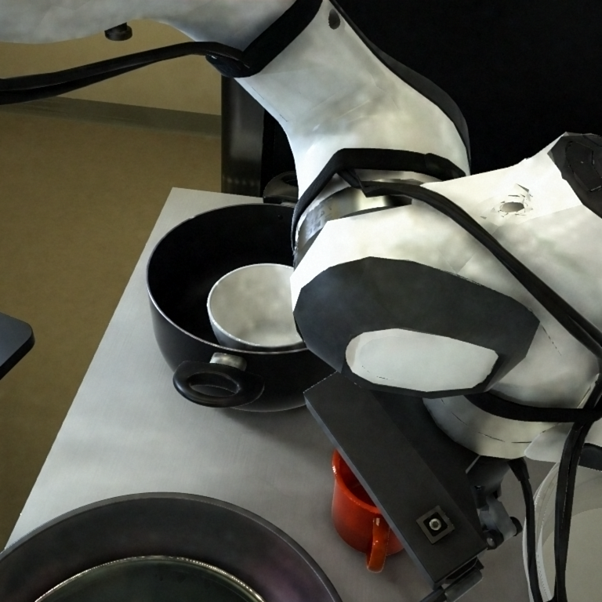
what is the distance from camera to the spot at pixel [142, 525] minus the distance to the spot at pixel [403, 498]
Reply in plain English. My estimate is 206 millimeters.
what is the distance from camera to the spot at pixel [54, 337] minus the distance to the spot at pixel [584, 263]
Reply in plain English. My estimate is 1745 millimeters.
what is the distance from camera to the spot at pixel [45, 445] minus the distance to the spot at pixel [392, 353]
Reply in plain English. My estimate is 1441 millimeters.
From the camera, how far is the spot at pixel [576, 342]? Reply in plain English. 319 millimeters, roughly.
I want to know how far the spot at pixel [142, 525] is from the spot at pixel [403, 498]. Reply in plain English. 292 millimeters
